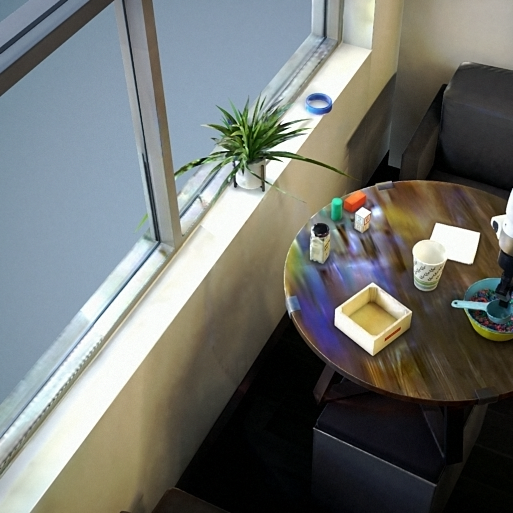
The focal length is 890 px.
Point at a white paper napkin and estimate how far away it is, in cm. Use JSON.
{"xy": [463, 241], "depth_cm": 238.3}
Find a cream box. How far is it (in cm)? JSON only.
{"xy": [363, 314], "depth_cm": 221.0}
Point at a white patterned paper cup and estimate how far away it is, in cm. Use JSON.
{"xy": [428, 251], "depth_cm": 225.6}
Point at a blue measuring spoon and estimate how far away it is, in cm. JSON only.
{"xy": [496, 316], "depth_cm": 206.9}
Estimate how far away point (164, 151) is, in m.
2.38
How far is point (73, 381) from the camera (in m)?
2.34
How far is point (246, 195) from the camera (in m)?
2.83
